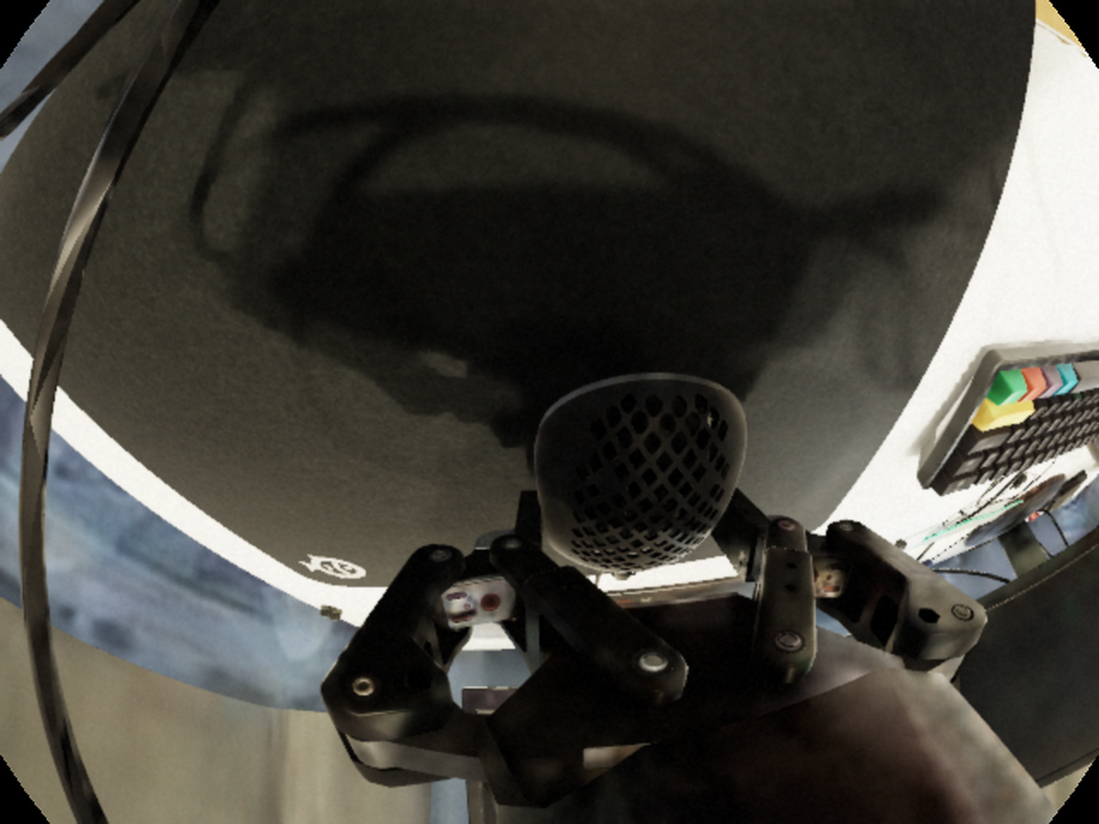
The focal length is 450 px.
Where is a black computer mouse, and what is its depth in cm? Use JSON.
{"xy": [608, 447], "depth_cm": 12.0}
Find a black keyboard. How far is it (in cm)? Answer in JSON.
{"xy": [1015, 385], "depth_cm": 13.7}
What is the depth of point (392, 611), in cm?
8.4
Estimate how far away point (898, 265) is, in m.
0.118
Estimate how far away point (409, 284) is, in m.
0.126
